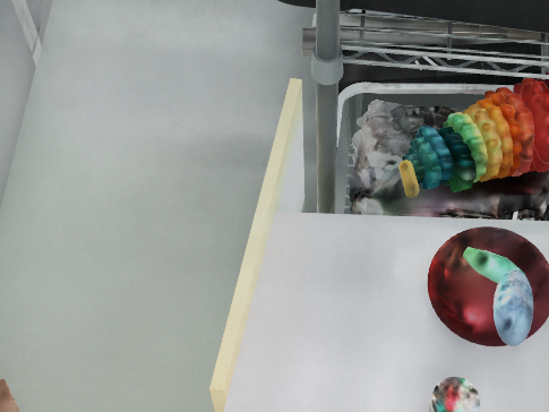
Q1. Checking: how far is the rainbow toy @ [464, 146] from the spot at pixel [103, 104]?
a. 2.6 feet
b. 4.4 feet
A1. a. 2.6 feet

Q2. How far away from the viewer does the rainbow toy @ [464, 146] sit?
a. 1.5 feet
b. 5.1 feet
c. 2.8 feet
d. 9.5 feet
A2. b. 5.1 feet

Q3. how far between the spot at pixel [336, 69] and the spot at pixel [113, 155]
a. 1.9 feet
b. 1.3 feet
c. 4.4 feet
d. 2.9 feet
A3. d. 2.9 feet

